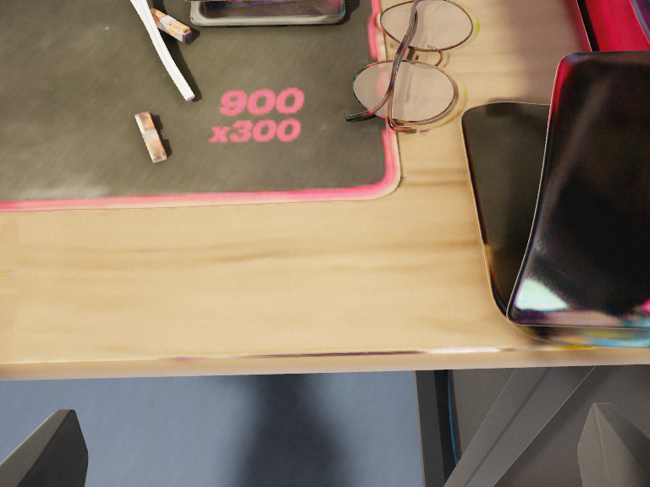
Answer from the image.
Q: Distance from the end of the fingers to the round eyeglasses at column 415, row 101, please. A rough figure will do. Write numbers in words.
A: fifteen inches
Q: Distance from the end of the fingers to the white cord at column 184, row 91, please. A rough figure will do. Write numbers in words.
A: fifteen inches
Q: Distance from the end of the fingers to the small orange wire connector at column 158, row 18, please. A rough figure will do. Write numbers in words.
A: seventeen inches
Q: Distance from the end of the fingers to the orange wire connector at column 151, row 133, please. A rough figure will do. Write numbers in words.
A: fourteen inches
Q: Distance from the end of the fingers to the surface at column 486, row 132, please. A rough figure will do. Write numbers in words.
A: fourteen inches
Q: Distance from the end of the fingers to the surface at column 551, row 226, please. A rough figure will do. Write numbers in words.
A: eleven inches
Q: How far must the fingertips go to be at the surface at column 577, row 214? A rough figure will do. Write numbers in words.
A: twelve inches
